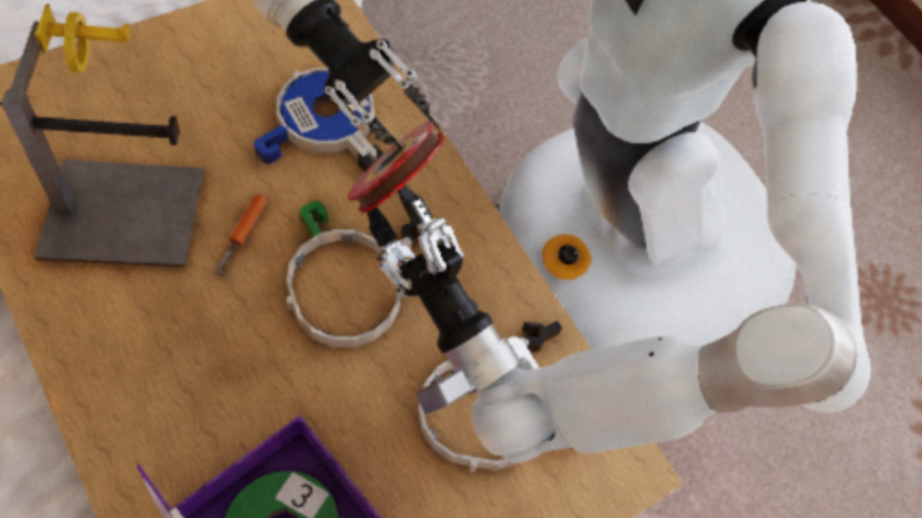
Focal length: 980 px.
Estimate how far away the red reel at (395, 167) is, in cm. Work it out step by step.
Real size ≈ 11.2 cm
Edges: (360, 203), (433, 130)
Size in pixels = √((433 - 360)² + (203 - 130)²) = 103 px
Distance = focal length × real size / size in pixels = 980 × 11.2 / 103 = 106.6 cm
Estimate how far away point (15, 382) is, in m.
1.235
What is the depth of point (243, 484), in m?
1.147
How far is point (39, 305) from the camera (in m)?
1.222
